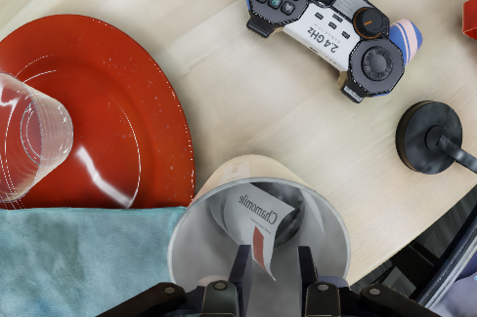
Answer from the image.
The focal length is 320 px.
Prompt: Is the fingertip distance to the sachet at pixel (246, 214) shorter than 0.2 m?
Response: Yes

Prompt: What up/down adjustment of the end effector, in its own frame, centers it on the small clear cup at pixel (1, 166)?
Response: 0.030 m up

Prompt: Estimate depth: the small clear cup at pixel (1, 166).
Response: 0.191 m

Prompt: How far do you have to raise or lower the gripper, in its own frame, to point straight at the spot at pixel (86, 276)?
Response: 0.069 m down

